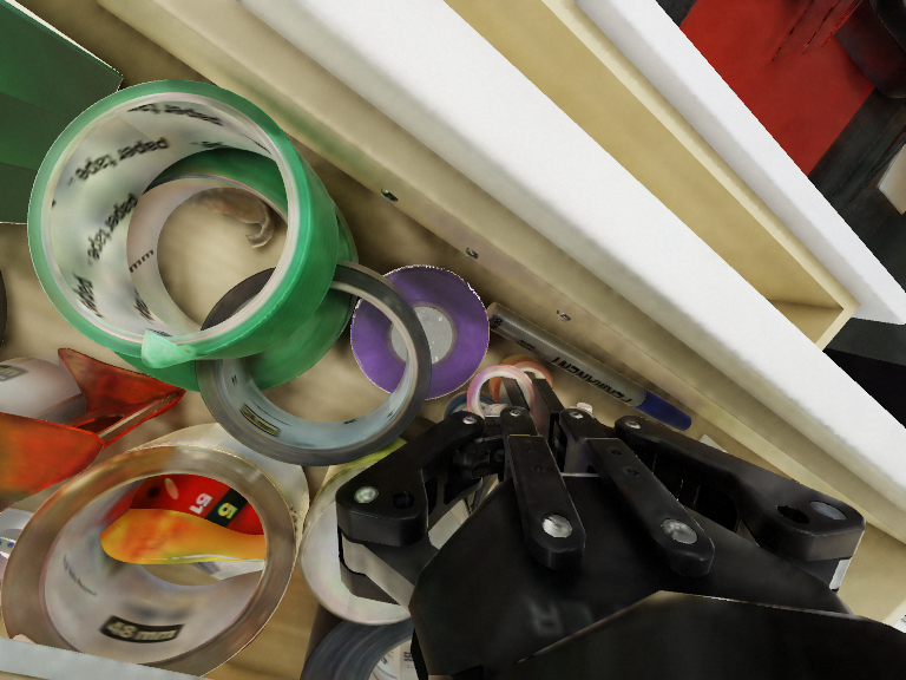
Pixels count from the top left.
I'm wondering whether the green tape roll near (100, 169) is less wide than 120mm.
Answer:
Yes.
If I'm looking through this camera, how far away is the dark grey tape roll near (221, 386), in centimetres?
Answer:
13.3
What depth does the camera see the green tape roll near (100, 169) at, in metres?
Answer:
0.113
